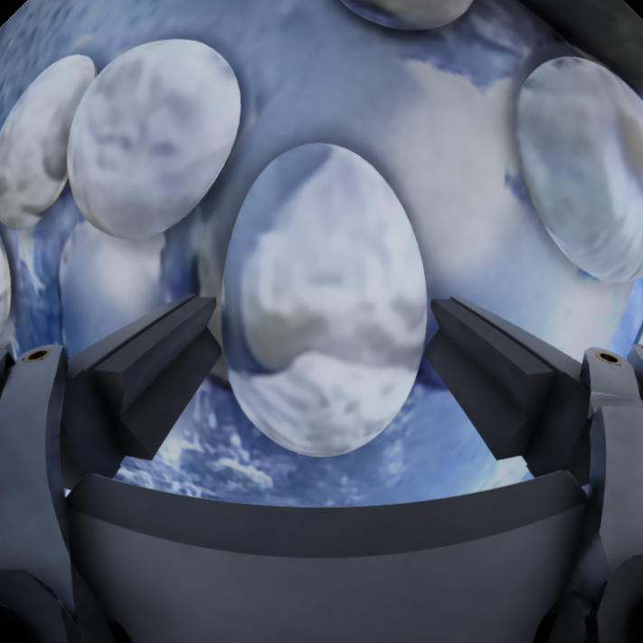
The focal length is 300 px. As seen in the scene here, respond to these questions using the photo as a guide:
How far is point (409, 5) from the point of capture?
6.6 cm

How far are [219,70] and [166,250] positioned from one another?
7.2cm

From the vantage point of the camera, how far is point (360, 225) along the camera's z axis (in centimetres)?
8.9

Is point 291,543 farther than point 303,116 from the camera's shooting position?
No

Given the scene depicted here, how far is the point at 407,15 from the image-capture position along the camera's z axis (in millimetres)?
69

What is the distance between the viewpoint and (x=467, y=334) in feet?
0.235

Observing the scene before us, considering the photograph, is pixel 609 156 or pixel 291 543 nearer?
pixel 291 543

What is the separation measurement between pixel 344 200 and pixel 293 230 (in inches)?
0.70

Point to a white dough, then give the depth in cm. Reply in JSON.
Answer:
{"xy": [315, 252], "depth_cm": 9.0}

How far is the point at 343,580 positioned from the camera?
0.61 inches

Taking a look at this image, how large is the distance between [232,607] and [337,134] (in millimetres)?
121

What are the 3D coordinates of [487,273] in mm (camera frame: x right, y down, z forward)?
(69, -20, 112)

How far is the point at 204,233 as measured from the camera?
0.108 metres

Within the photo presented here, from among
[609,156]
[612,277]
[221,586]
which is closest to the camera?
[221,586]

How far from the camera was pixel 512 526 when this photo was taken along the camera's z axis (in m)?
0.018

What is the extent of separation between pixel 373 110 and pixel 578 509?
0.122m

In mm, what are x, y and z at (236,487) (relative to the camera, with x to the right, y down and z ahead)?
(-49, 96, 152)

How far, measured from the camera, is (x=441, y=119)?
0.093m
